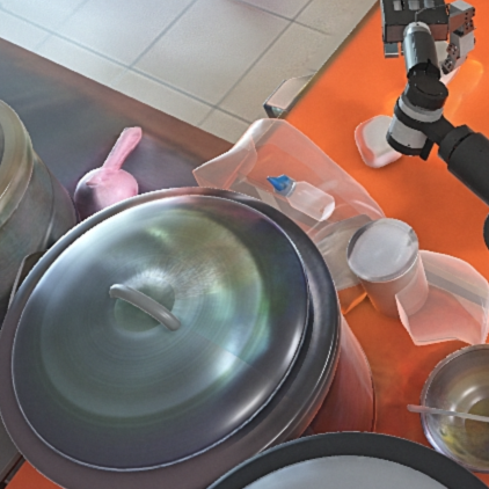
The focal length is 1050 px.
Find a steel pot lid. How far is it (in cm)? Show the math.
Position in the image: (165, 350)
Opposite edges: (47, 446), (273, 220)
Span in pixels = √((273 − 47)² + (446 − 220)²) = 320 px
Actual span ≈ 41.5 cm
Distance = focal length × actual span ÷ span in pixels = 1050 × 41.5 ÷ 320 = 136.2 cm
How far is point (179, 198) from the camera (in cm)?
151.5
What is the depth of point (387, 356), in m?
1.675
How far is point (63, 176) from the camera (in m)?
2.046
